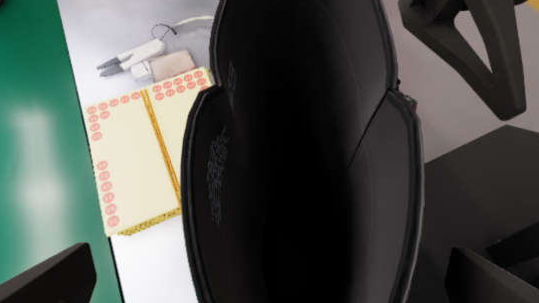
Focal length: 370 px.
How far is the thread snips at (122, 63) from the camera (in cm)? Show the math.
Real span ≈ 10.1 cm
Endpoints: (99, 75), (163, 43)
Apparent span = √((163 - 99)² + (75 - 43)²) = 72 px
Distance from the camera = focal length · real span / apparent span = 370 · 10.1 / 72 = 51.9 cm
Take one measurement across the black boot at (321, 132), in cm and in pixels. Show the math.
Real span ≈ 5.8 cm
Endpoints: (183, 132), (421, 132)
Apparent span = 421 - 183 = 238 px
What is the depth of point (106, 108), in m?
0.464
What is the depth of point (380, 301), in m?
0.080
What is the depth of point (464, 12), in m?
1.590
